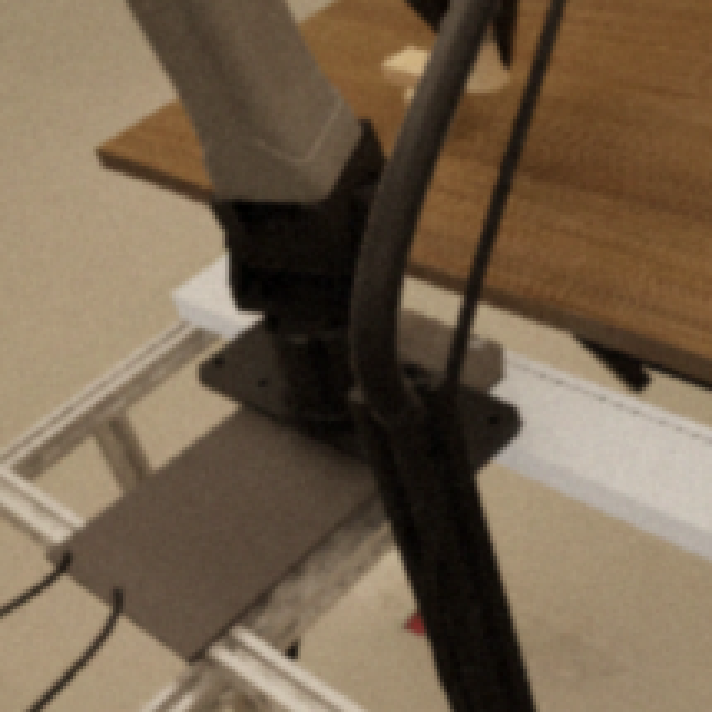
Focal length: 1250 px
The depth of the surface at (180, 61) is 54.9 centimetres.
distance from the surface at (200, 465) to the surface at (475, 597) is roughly 33.2 centimetres
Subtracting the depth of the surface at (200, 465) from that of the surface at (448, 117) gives -37.1 centimetres.
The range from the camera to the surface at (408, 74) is 89.3 centimetres.
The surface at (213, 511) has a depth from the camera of 65.5 centimetres.
